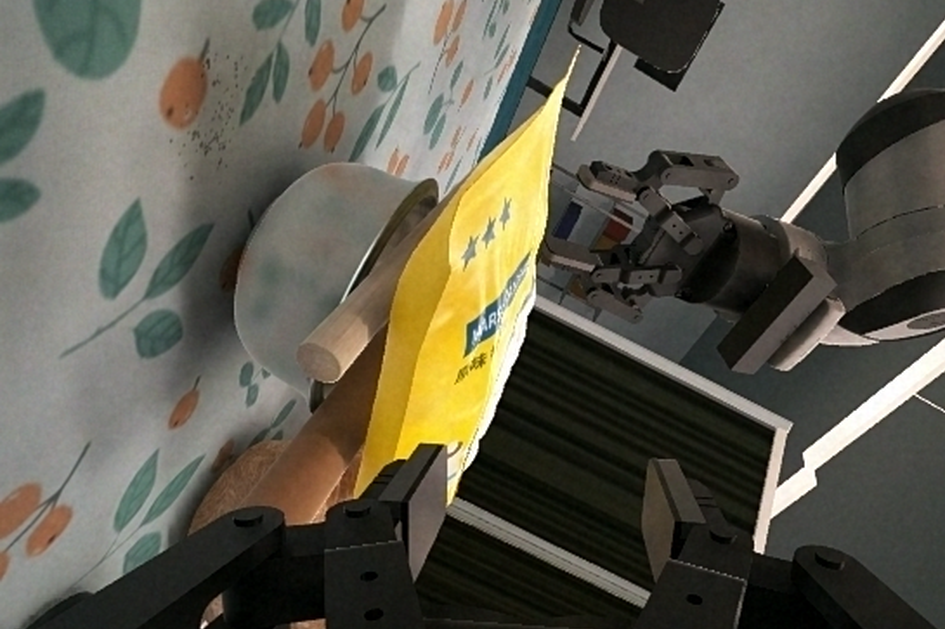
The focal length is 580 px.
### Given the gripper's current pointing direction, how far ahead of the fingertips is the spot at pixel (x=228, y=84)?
2.9 inches.

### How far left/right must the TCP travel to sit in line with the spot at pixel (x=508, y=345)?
Left 1.0 inches.

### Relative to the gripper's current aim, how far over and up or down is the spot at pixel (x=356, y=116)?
Left 4.4 inches, then up 5.0 inches.

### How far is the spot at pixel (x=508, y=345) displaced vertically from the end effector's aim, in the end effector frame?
Up 0.4 inches.

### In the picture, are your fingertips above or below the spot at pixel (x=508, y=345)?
Below.

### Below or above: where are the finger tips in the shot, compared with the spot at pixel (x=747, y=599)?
Above.

